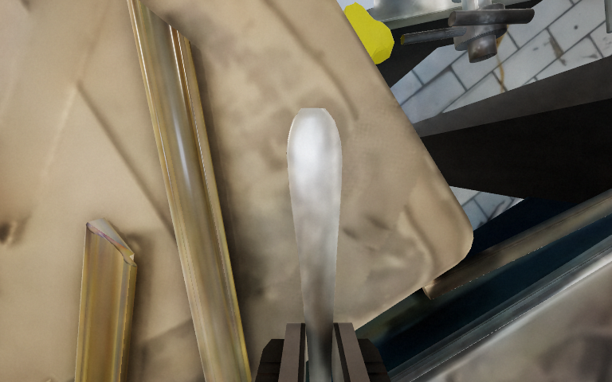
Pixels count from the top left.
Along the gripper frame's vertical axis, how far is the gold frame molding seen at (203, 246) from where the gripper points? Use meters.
0.022 meters up
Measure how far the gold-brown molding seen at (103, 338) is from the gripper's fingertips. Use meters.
~0.132 meters
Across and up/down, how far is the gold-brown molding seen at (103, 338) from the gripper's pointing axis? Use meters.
0.117 meters left; 0.031 meters down
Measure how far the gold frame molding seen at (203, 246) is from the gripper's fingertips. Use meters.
~0.083 meters
